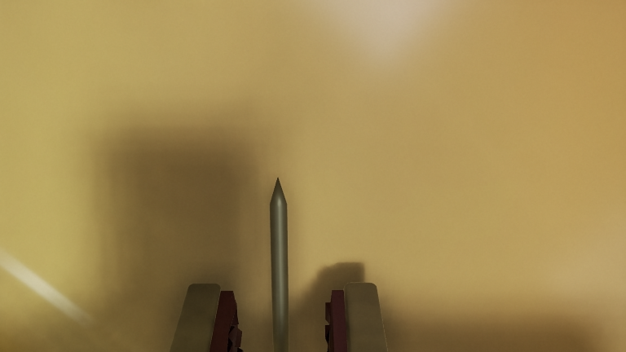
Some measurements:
Prompt: How far from the camera would you say the grey nail located at (275,256) is, in centimeters? Number only.
Response: 10.2

Prompt: Would pixel (218,340) be more than 4 cm from the camera in this shot? (yes/no)
Response: Yes

Prompt: Distance of pixel (140,244) from the lens, in centimeters? Number only.
Response: 10.4

Prompt: the camera and pixel (414,322) more than 6 cm apart? (yes/no)
Response: Yes

Prompt: how far apart pixel (389,295) and the grey nail located at (275,256)
Use centimeters. Number only.
Response: 2.3

